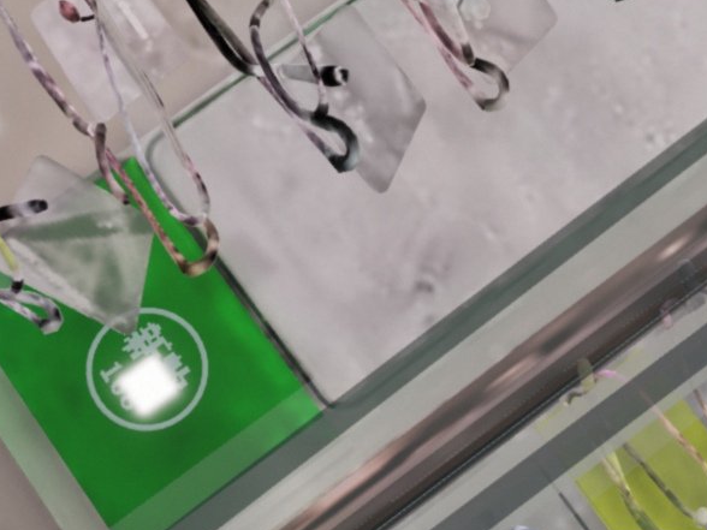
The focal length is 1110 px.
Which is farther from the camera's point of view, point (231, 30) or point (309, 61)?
point (231, 30)

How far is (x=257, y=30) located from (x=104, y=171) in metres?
0.046

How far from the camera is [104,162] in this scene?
0.743ft

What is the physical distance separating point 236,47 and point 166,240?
1.94 inches

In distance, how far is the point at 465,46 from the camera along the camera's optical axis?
0.232m

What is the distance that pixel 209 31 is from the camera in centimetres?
25.8

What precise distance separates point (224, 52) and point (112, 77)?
0.137 feet

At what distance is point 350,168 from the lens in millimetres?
238

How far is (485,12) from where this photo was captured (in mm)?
228

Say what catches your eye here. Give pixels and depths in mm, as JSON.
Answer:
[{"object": "black folded eyeglasses", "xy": [361, 91], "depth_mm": 254}, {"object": "pink folded eyeglasses", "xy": [483, 30], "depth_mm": 257}]

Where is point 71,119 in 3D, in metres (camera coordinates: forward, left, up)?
(0.248, 0.063, 0.032)

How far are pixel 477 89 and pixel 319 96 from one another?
39mm

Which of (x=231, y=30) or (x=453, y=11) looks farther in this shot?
(x=231, y=30)

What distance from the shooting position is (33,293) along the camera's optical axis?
22.8cm

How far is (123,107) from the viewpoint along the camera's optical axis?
0.714ft

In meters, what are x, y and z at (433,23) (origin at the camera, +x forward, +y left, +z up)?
(0.242, -0.017, 0.053)

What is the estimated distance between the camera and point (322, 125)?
23.3 cm
